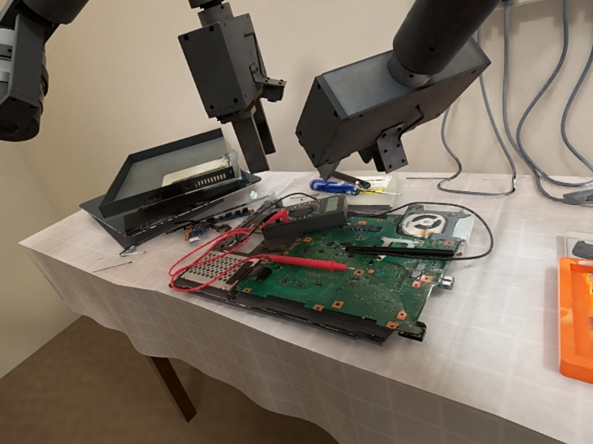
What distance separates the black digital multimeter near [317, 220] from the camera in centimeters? 52.9 cm
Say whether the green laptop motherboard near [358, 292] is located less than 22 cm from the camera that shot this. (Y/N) N
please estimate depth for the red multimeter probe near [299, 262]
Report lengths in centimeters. 46.7 cm
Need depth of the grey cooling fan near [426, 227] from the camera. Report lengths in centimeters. 49.1 cm
